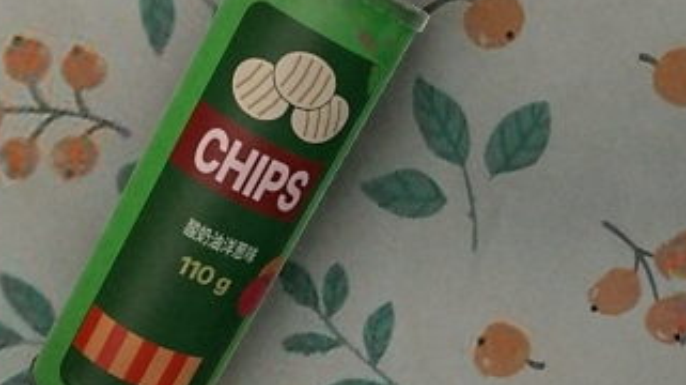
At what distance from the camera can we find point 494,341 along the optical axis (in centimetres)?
41.4

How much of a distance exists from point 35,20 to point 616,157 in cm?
24.1

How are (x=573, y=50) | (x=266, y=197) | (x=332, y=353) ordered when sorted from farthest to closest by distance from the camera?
(x=332, y=353), (x=573, y=50), (x=266, y=197)

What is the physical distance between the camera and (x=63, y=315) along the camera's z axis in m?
0.374

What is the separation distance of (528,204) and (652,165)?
2.05 inches

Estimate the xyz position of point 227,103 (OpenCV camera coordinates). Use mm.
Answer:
(-39, -30, 337)

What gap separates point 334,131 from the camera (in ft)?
1.135

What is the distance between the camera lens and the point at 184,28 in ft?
1.316

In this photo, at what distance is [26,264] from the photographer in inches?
16.69

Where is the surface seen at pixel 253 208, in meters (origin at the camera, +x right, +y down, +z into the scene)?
(-0.031, 0.006, 0.344)

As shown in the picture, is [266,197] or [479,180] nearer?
[266,197]

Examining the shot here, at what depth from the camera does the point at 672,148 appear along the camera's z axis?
1.294ft

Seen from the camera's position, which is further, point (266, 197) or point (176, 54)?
point (176, 54)

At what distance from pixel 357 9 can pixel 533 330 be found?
163 millimetres

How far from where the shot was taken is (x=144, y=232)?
350 mm

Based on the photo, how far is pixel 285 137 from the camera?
33.8cm

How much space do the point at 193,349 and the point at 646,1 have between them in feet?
0.720
